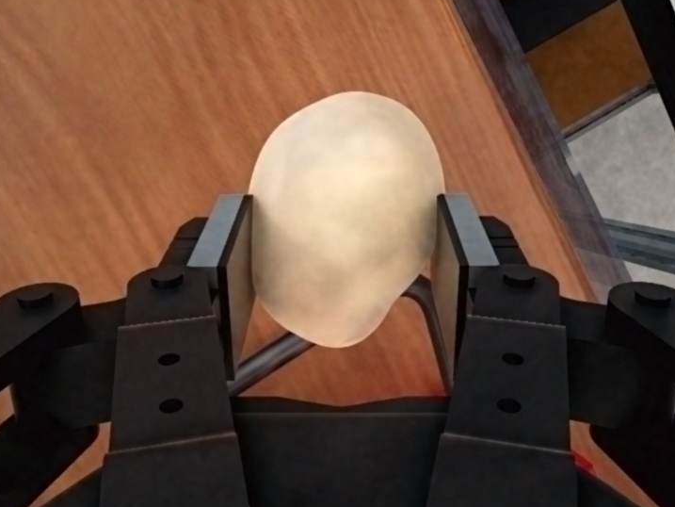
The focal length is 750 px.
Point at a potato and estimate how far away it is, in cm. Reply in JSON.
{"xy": [332, 170], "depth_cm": 14.8}
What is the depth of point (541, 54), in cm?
81.4
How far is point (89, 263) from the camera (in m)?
0.25
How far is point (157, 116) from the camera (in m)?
0.25
